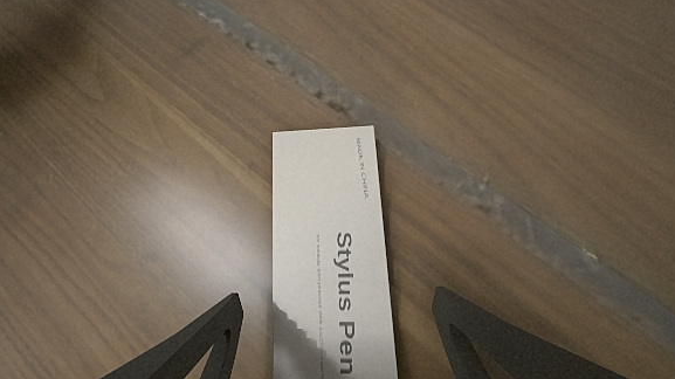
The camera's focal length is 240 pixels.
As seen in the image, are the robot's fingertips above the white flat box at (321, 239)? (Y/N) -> N.
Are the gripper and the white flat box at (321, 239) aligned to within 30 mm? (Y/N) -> Y
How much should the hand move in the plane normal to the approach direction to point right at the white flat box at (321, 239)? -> You'd move 7 mm to the left and 16 mm up.
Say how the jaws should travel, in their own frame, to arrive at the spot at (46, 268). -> In the end effector's own frame, reaching the spot at (46, 268) takes a move of 173 mm to the left, 10 mm down and 32 mm forward.
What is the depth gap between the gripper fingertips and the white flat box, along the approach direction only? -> Estimated 26 mm.
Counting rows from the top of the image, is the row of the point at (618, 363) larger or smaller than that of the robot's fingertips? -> The row number is larger for the point at (618, 363).
